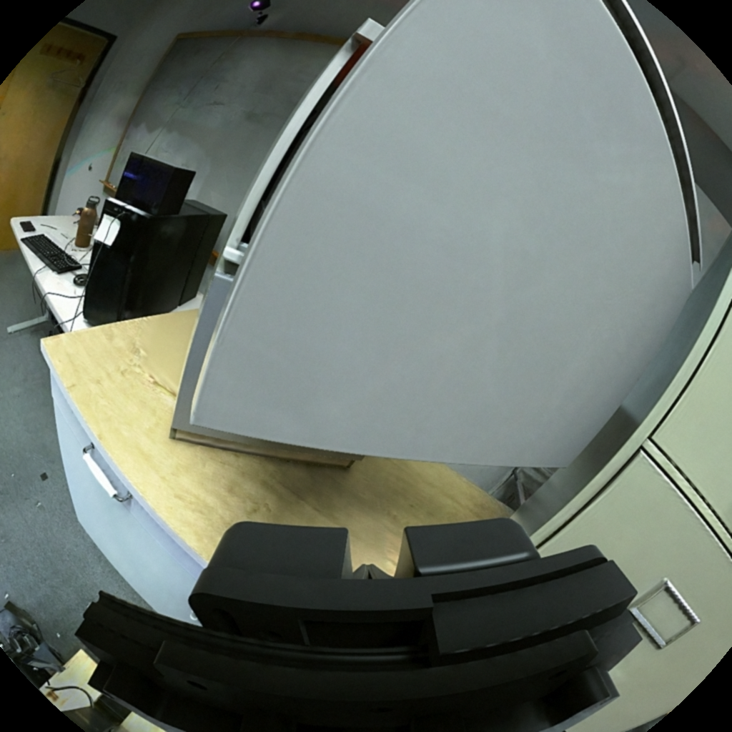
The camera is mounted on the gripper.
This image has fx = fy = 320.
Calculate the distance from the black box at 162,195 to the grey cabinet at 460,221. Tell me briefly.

Just about 34.9 in.

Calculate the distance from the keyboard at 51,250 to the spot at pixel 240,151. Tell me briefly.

Just about 39.2 in.

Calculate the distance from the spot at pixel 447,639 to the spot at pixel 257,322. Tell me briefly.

Just about 3.7 in.

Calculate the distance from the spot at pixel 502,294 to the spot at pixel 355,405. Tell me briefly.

Just about 3.1 in.

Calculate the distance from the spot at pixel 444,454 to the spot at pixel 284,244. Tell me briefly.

Just about 5.7 in.

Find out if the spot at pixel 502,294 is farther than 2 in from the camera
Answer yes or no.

Yes.

